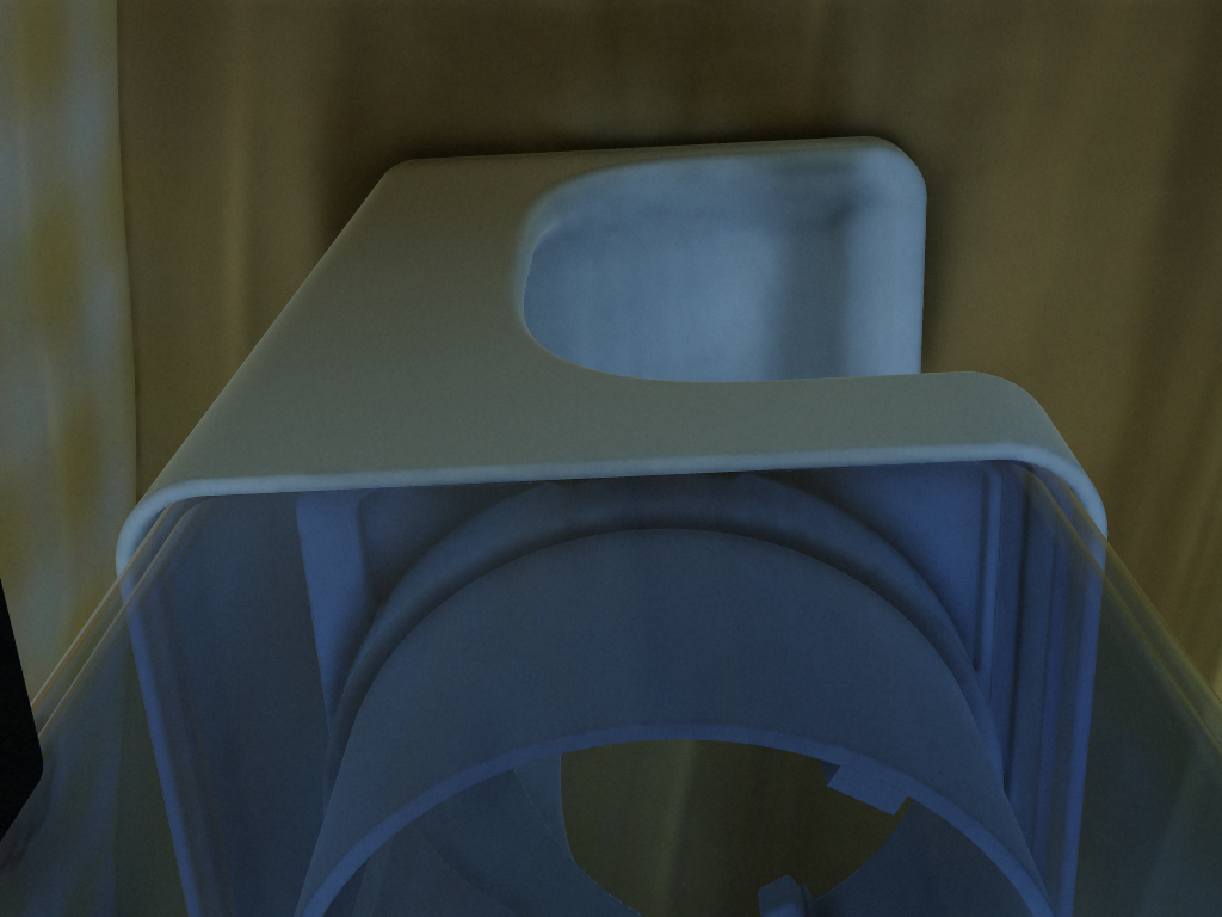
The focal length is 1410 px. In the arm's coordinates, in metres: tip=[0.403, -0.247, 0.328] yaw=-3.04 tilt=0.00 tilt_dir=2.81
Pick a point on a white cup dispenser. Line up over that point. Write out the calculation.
White cup dispenser: pixel (611, 258)
Going straight down, the gripper lands at: (623, 33)
Gap right in the picture ≈ -0.005 m
Gap up in the picture ≈ -0.049 m
Picture right, in the arm's axes = (cos(yaw), sin(yaw)) = (cos(-3.04), sin(-3.04)) = (-0.995, -0.101)
Picture up, in the arm's axes = (-sin(yaw), cos(yaw)) = (0.101, -0.995)
Move = gap right × picture right + gap up × picture up = -0.005 × (-0.995, -0.101) + (-0.049) × (0.101, -0.995) = (0.000, 0.049) m
Target = tip + move = (0.403, -0.247) + (0.000, 0.049) = (0.403, -0.198) m
Length of the move = √(0.000² + 0.049²) = 0.049 m
Lined up before moving (within 0.02 m)? 0.049 ≥ 0.02, so no
